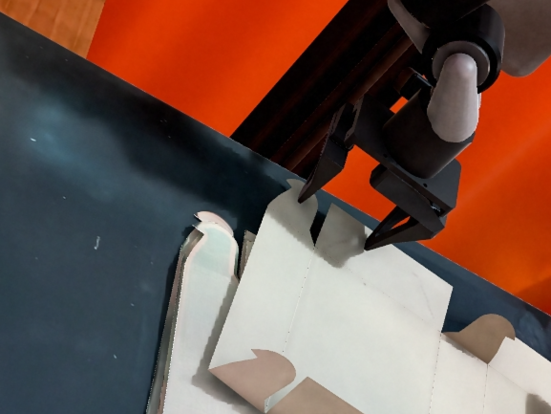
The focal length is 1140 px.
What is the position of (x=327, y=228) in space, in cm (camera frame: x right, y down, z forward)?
(4.3, 1.8, 95.6)

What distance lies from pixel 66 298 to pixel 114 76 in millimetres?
241

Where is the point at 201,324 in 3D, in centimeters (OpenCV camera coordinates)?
(-5.3, 8.4, 81.4)

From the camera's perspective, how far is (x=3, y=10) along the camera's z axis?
116.8cm

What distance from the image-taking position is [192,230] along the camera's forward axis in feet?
2.911

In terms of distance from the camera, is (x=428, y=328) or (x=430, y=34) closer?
(x=430, y=34)

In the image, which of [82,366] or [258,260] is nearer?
[82,366]

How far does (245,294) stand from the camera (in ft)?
2.781

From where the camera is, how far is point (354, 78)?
53.07 inches

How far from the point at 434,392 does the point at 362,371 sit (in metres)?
0.074

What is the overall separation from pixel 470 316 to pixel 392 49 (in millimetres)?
391

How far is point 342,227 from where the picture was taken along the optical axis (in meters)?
0.966

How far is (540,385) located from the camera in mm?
1006

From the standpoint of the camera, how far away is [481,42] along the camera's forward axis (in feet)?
2.635

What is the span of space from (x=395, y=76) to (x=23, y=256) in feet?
2.212

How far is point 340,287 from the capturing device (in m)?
0.926

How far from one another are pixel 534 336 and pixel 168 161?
39.9 centimetres

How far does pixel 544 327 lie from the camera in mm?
1095

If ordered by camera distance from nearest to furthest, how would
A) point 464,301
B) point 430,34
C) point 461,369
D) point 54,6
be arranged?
point 430,34
point 461,369
point 464,301
point 54,6

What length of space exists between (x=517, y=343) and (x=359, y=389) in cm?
21.7

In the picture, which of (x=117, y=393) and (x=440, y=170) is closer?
(x=117, y=393)

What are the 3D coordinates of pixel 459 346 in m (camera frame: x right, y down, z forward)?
(0.158, 0.119, 0.972)

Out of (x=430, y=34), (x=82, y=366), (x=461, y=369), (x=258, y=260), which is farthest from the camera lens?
(x=461, y=369)
